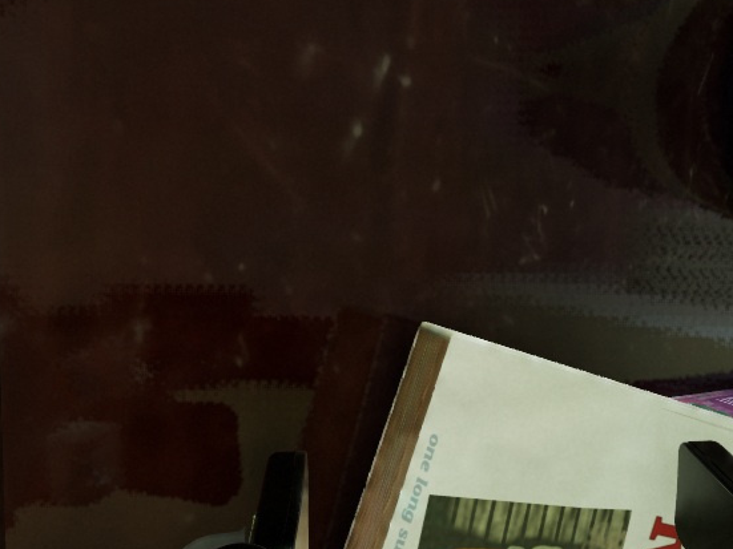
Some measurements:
Input: What distance is there between point (254,529) and point (343,386) (centimetres)? Number only.
Output: 5.6
Input: Depth estimate for point (343,386), please. Report lengths in centimetres. Number only.
Output: 17.7
Input: Determine the distance from point (131,281) to point (276,539). Report lengths in centimetres. Number only.
Output: 5.4
Input: Which is more close to camera, point (217,499) or point (254,529)?
Output: point (254,529)
Input: Give me the direct distance from point (322,516) to point (616,206). Report lengths in centimetres. Number only.
Output: 12.4
Input: Range to point (616,206) (centimetres)? Number only.
Output: 23.0
Input: What's nearer the camera in this picture, point (276,539) or point (131,281)?
Output: point (276,539)
Input: Camera distance of point (322,516) (centimetres)? Number only.
Output: 17.9
